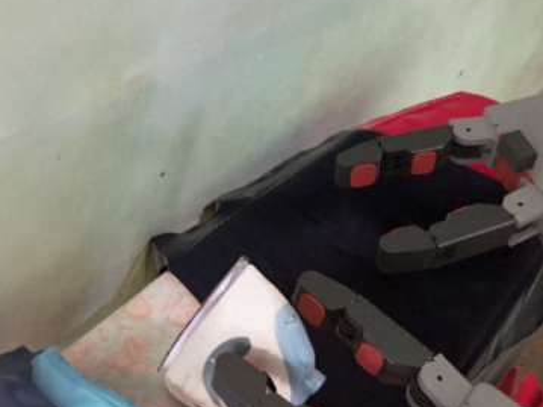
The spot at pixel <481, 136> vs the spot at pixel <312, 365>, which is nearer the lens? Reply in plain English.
The spot at pixel <312, 365> is closest.
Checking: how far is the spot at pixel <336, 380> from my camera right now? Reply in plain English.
I'd estimate 32.5 in.
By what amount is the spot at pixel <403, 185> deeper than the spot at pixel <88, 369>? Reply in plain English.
The spot at pixel <403, 185> is 9.6 in farther back.
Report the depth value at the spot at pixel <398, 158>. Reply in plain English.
I'd estimate 33.7 in.
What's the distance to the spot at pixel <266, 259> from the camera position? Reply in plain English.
It's 36.9 in away.
